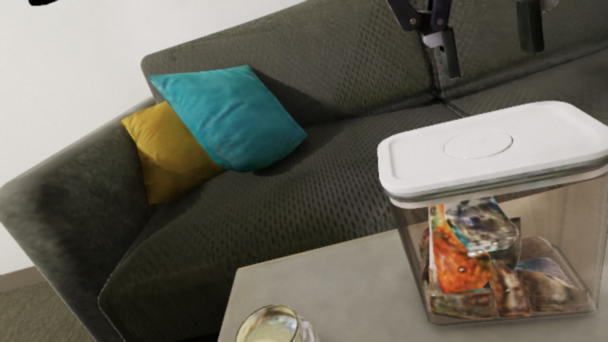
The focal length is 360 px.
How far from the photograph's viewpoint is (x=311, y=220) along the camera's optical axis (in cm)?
62.3

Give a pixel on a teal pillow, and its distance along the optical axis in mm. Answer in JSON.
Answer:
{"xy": [222, 115], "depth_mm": 767}

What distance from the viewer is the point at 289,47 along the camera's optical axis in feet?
3.24

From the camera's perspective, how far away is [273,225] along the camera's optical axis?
0.64 m

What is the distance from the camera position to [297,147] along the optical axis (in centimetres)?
90.5

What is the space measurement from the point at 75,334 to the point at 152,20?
1103 mm

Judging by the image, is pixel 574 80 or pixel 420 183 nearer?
pixel 420 183

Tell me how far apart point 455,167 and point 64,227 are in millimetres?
684

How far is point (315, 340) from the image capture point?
0.32m

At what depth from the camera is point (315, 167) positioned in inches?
30.35

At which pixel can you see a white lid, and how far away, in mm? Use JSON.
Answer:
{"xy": [562, 144], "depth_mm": 253}

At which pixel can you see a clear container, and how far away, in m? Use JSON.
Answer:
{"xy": [534, 248], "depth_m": 0.274}

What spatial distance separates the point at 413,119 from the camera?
94.7 cm

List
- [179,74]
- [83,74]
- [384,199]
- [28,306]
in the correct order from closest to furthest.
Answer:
[384,199] → [179,74] → [83,74] → [28,306]

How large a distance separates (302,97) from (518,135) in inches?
30.47

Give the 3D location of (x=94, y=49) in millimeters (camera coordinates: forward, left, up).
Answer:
(1232, 718, 415)

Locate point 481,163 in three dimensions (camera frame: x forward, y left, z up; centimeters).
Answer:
(26.4, -13.0, 0.5)

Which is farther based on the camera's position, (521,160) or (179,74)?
(179,74)

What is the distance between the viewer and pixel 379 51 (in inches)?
37.98

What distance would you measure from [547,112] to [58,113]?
152.5 cm
